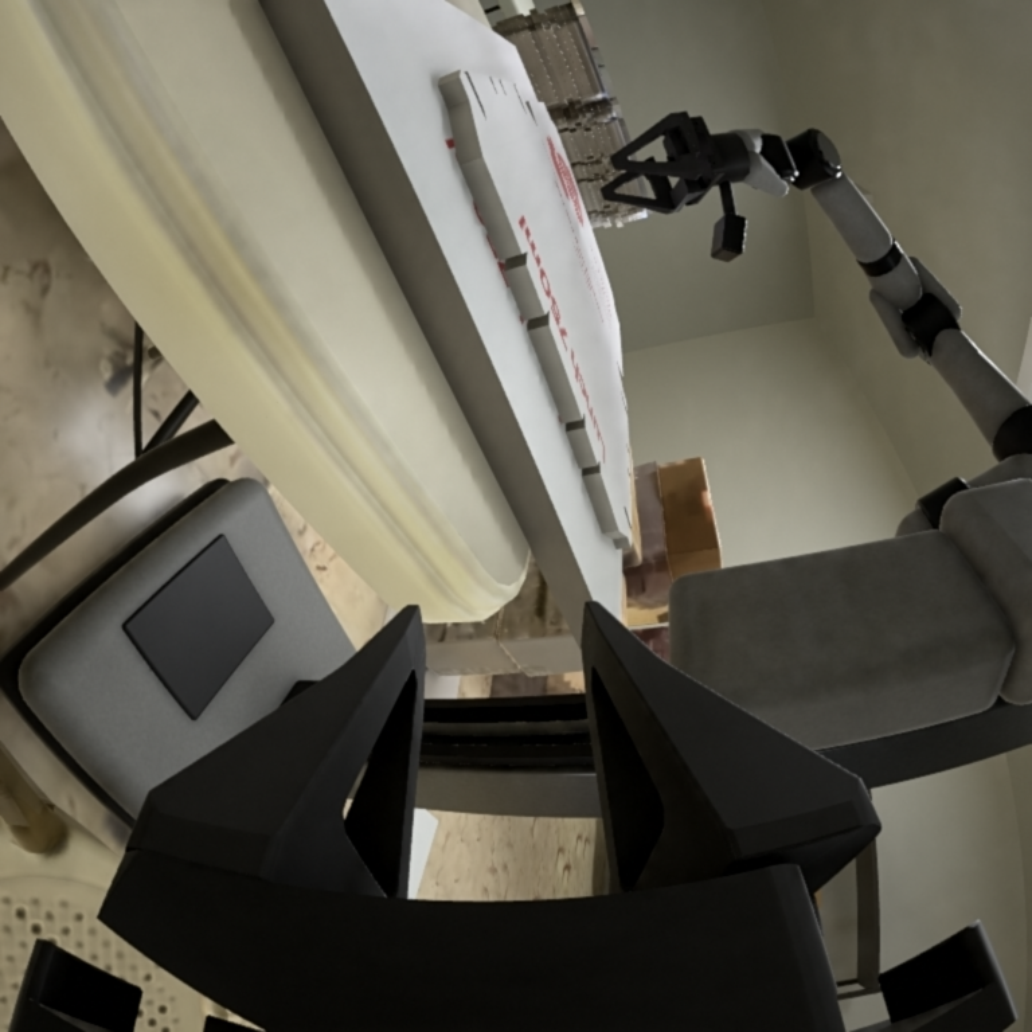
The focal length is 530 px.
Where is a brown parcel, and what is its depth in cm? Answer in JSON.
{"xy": [695, 511], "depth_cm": 169.4}
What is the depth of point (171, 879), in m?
0.035
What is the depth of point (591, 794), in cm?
47.4
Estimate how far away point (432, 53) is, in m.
0.163
